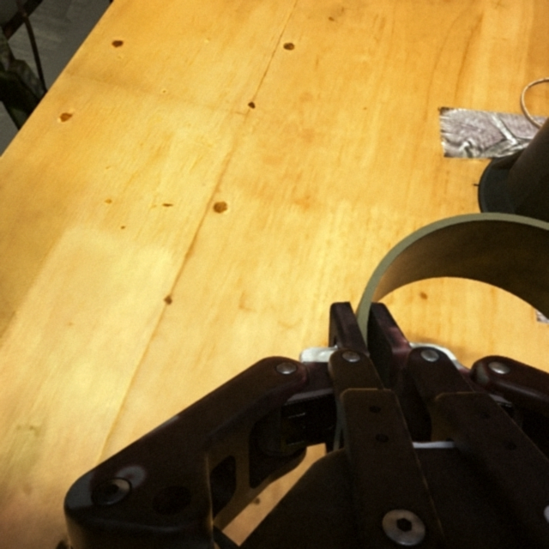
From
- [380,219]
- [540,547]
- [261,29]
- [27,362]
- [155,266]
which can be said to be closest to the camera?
[540,547]

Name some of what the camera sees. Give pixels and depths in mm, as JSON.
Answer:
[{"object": "short open cylinder", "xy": [521, 268], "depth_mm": 188}]

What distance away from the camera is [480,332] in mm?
267

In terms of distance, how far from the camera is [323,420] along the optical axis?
0.391 ft

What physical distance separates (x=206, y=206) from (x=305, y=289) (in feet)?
0.274

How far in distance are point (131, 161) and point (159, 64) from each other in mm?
94

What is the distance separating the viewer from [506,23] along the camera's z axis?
0.394 m

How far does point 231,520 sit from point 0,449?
0.178 metres

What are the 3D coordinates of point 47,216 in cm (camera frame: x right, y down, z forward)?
(-13.9, -3.5, 29.3)

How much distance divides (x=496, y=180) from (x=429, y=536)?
28.8 cm

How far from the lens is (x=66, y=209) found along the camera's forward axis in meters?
0.296

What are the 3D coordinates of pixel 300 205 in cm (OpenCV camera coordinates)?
(1.7, -4.4, 30.3)

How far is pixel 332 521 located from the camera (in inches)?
3.00

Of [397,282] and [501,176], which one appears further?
[501,176]

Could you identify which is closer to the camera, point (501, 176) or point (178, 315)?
point (178, 315)

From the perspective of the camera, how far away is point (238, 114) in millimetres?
337

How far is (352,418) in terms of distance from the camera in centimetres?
9.2

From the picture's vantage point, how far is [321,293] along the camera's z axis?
0.902ft
